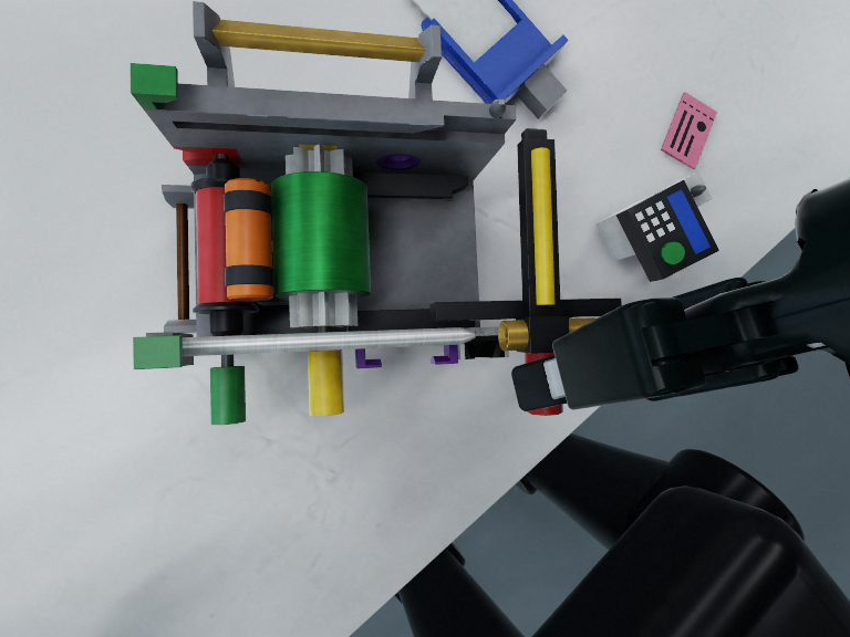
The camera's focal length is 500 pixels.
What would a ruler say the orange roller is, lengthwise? 5.8 cm
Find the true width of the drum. 4.6 cm
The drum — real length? 8.8 cm
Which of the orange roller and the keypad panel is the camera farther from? the keypad panel
